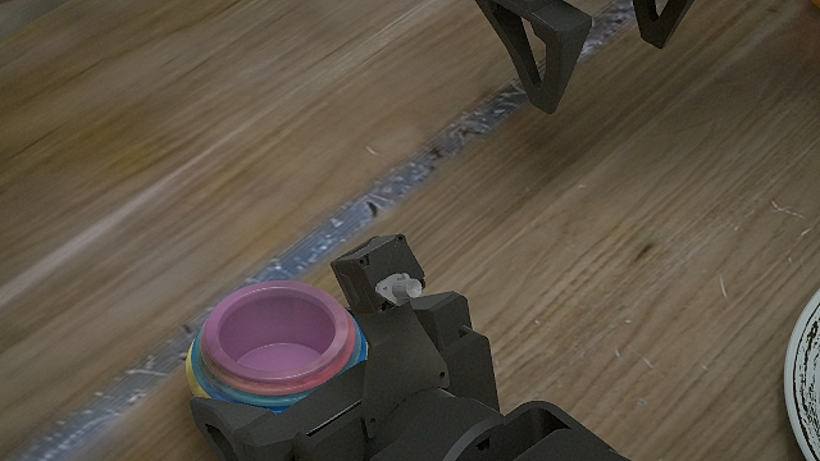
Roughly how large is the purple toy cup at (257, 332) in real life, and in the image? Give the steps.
Actual size ≈ 6.5 cm
Opposite edges: (204, 332), (348, 332)
Size in pixels = 348 - 204 = 144 px
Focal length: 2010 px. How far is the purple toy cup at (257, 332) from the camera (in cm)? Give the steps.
Distance from the camera = focal length × actual size / size in pixels = 2010 × 6.5 / 144 = 90.7 cm
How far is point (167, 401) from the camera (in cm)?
96.9
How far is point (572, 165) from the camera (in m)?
1.10
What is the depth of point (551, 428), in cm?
83.5
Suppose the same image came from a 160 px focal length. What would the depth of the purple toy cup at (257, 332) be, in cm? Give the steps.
Distance from the camera = focal length × actual size / size in pixels = 160 × 6.5 / 144 = 7.2 cm
